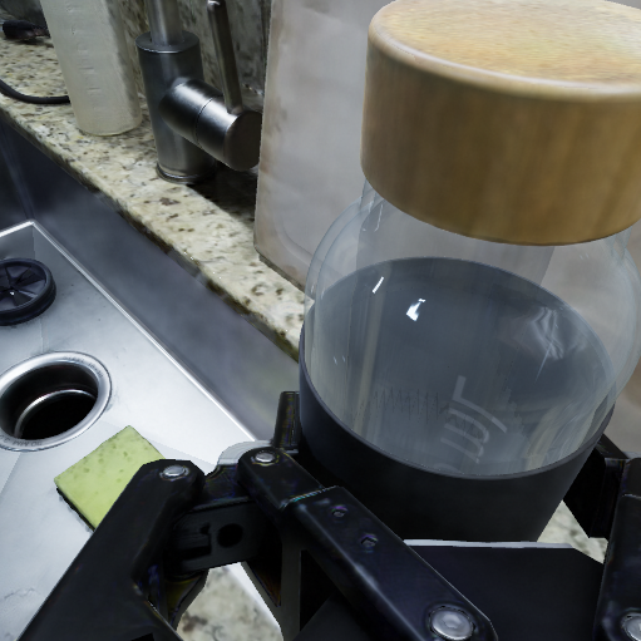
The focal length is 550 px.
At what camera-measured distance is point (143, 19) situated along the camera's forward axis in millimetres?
533

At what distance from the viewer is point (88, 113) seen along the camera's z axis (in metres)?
0.518

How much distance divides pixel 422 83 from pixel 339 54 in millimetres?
246

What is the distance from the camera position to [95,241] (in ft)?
1.836

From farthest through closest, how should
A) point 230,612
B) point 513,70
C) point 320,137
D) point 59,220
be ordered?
point 59,220
point 320,137
point 230,612
point 513,70

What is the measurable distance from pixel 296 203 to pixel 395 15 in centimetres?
27.7

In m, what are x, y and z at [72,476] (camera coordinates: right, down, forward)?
(-0.196, 0.123, 0.436)

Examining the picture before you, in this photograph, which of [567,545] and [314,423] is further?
[314,423]

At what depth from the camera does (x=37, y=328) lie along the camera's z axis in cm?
57.7

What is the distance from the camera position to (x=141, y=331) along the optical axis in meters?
0.568

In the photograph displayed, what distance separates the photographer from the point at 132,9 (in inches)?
21.22

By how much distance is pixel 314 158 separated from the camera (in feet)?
1.098

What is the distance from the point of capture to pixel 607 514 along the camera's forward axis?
12.6 cm

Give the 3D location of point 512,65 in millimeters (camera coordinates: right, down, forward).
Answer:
(24, -31, 70)

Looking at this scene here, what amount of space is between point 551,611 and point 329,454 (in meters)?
0.053

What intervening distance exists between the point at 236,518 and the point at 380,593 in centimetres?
4.7
